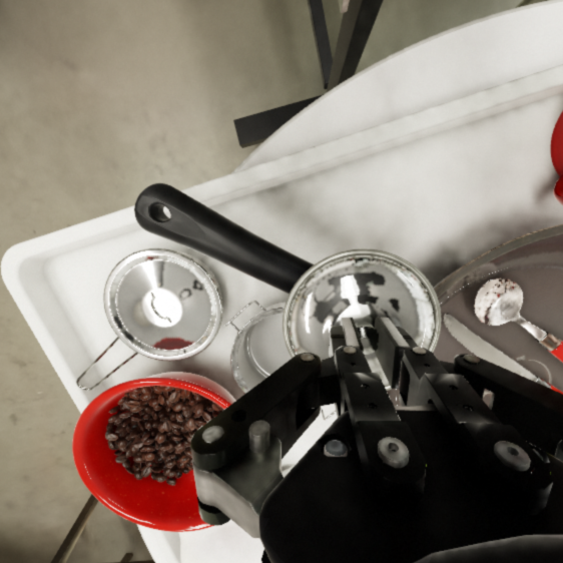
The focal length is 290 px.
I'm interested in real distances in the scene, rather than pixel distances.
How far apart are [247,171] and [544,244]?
0.243m

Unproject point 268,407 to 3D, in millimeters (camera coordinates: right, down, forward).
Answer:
(-4, 39, 91)

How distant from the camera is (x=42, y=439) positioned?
1264 mm

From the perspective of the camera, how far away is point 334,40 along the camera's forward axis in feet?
2.748

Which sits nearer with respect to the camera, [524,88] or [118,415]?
[524,88]

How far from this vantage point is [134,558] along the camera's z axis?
1411 millimetres

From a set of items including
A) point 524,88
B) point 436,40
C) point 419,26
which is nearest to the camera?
point 524,88

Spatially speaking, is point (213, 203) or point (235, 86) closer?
point (213, 203)

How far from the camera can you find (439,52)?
0.710ft

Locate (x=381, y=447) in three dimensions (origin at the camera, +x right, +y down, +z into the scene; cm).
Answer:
(2.2, 3.7, 6.2)

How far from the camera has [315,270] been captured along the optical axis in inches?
6.62

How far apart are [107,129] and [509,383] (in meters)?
1.168

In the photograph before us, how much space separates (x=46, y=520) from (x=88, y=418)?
5.790 ft

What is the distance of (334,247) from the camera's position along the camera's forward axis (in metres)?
0.253

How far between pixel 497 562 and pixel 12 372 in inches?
63.64

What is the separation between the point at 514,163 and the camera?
22.6 centimetres

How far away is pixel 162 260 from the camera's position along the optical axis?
23.9 cm
